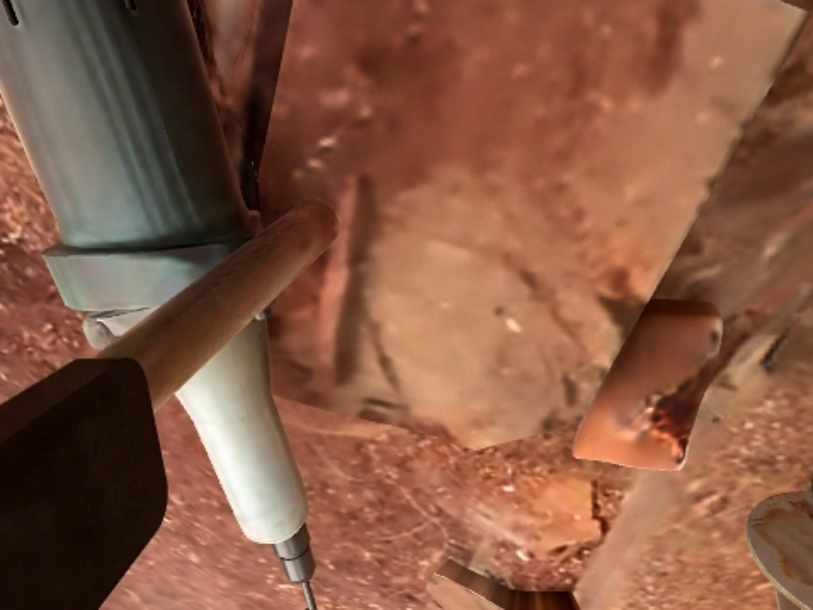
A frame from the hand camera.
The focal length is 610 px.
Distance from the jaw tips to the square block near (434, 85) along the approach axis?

14.1 cm

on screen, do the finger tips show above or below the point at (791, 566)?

Above

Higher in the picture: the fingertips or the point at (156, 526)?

The fingertips

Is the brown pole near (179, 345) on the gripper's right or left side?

Left

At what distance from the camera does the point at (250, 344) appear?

23.4 cm

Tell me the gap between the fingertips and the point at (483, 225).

14.8 cm

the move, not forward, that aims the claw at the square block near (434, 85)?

1.5 cm left; 4.5 cm up

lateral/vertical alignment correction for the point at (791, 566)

10.9 cm right; 11.2 cm down

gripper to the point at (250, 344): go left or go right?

Left

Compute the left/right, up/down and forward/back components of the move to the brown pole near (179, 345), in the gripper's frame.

7.6 cm left; 1.9 cm down; 6.8 cm forward

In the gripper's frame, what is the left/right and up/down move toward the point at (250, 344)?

8.7 cm left; 4.7 cm down

